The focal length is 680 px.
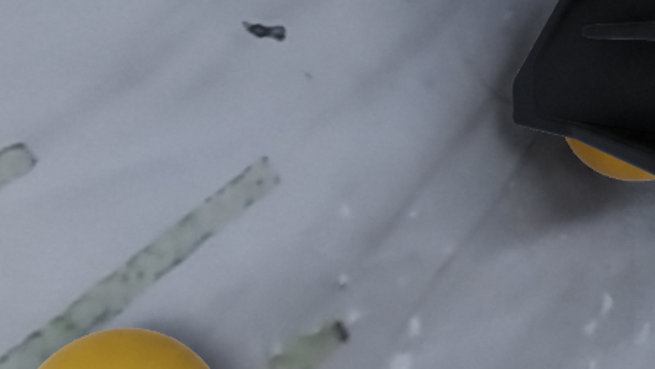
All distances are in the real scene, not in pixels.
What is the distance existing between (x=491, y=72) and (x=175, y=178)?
4.14 inches

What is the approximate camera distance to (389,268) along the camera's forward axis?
173 millimetres

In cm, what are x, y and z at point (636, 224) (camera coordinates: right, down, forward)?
(8.8, 1.1, 20.0)

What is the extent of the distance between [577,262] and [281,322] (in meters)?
0.085

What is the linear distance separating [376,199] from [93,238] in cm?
7.4

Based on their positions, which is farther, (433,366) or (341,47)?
(341,47)

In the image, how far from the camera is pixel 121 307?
151 mm

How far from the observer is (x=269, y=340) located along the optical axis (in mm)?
156

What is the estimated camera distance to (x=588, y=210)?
198 mm

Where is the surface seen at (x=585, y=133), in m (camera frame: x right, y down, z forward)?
(0.055, -0.011, 0.150)

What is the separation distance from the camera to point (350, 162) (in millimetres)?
186

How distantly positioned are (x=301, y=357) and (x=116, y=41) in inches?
3.95

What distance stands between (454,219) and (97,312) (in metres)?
0.095

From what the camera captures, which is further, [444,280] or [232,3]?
[232,3]

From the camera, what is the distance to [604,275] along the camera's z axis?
18.8 cm

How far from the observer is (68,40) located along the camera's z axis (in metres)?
0.183

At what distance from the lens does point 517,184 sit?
19.6 cm

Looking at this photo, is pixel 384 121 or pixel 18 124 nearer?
pixel 18 124

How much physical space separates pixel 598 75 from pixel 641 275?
6.9cm

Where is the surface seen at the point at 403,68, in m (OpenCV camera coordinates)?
(0.023, -0.035, 0.207)

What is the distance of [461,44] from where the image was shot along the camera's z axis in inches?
8.57
